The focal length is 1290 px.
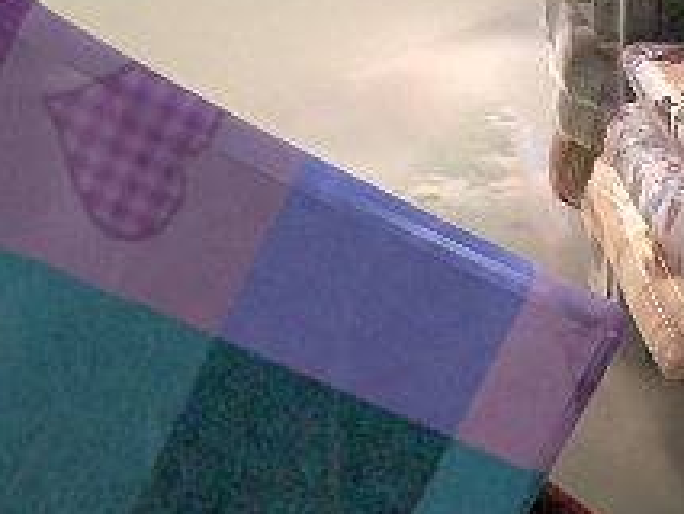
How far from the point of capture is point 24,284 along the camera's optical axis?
34.2 cm

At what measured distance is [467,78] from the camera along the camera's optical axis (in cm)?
205.1

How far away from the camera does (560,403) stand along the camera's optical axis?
352 mm

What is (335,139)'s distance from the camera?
1.786m

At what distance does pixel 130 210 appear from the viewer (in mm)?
338

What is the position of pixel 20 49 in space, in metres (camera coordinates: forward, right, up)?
(0.329, -0.076, 0.050)

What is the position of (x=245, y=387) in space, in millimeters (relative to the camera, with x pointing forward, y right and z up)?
(349, -24, -34)

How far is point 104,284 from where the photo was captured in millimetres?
343

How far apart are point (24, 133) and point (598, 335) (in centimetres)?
15.6

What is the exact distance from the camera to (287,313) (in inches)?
13.58

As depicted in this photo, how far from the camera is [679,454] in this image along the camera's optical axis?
0.989 m

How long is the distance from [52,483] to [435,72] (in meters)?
1.792

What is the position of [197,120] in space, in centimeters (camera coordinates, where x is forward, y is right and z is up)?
(33.4, -3.5, 3.4)

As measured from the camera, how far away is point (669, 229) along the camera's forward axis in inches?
34.03
